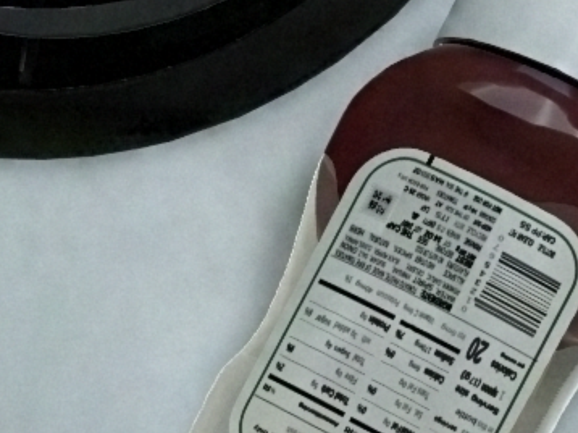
Which is farther out, the spot at pixel (181, 79) or the spot at pixel (310, 428)?

The spot at pixel (181, 79)

Is the spot at pixel (10, 8) in front of the tomato ketchup bottle @ (498, 264), as seen from the camera? Return a boolean.

False

How far is the spot at pixel (551, 130) from where the picture was taken?

Roughly 413 mm

Where along the depth axis is the spot at pixel (192, 238), counting from the camera?

Roughly 473 mm

Estimate the true distance between the spot at pixel (192, 238) and the spot at pixel (310, 428).

Roughly 77 mm

the depth at the spot at pixel (23, 149)?

Roughly 479 mm

